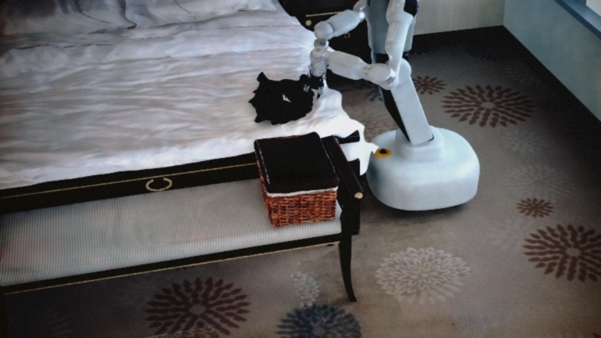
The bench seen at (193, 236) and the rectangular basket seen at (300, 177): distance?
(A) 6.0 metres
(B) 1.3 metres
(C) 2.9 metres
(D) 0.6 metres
(D) 0.6 metres
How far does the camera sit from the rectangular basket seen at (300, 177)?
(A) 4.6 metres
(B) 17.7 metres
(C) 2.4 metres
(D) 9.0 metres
(A) 4.6 metres
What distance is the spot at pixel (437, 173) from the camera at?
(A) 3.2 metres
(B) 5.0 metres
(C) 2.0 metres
(B) 5.0 metres
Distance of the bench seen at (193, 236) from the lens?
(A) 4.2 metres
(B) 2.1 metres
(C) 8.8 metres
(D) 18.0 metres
(A) 4.2 metres
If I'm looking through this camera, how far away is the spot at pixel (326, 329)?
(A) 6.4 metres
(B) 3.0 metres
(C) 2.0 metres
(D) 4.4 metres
(D) 4.4 metres
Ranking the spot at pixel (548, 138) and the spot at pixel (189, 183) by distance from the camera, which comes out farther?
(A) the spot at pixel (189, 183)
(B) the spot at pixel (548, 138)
(B) the spot at pixel (548, 138)
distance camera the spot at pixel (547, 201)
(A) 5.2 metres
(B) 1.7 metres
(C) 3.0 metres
(A) 5.2 metres
